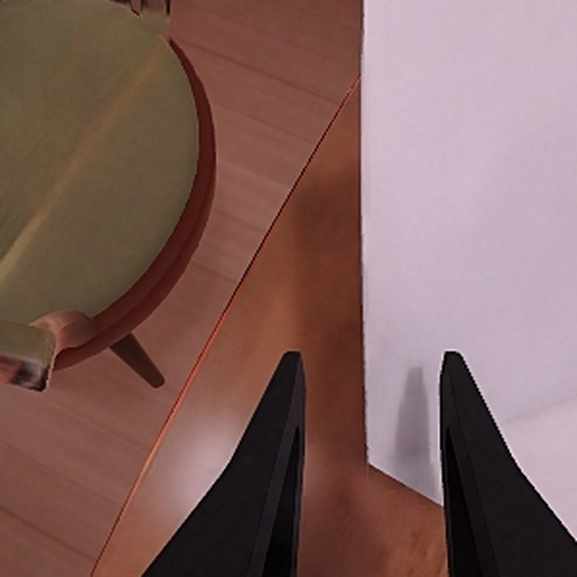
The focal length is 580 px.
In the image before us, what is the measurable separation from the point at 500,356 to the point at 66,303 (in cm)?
54.3

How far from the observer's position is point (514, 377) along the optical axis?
16.1 centimetres

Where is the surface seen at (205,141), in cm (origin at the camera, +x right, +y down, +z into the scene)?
(-10.9, -18.5, 72.1)

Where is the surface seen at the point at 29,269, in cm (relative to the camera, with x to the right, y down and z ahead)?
(-29.1, -1.6, 60.8)

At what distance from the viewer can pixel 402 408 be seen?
0.147 meters

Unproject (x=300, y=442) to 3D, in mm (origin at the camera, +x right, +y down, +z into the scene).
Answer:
(2, 32, 118)

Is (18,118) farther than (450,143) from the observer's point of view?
Yes

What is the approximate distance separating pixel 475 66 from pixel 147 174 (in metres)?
0.564

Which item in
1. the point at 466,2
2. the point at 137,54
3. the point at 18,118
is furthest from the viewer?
the point at 137,54

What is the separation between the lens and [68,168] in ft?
2.112

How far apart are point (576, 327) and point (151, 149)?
0.585 metres

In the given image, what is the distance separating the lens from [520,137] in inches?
5.84

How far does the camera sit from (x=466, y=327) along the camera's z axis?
151 mm

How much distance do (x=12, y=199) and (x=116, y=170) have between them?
0.432 ft

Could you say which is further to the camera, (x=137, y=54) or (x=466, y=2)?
(x=137, y=54)

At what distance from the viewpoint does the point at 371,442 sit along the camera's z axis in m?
0.145

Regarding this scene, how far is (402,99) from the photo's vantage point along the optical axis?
0.132 m

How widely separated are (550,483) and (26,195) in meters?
0.632

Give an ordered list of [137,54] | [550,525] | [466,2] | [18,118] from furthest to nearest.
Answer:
[137,54], [18,118], [466,2], [550,525]

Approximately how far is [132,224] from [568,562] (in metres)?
0.618

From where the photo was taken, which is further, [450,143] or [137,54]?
[137,54]

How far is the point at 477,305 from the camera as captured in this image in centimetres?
15.2

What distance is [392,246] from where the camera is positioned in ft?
0.454
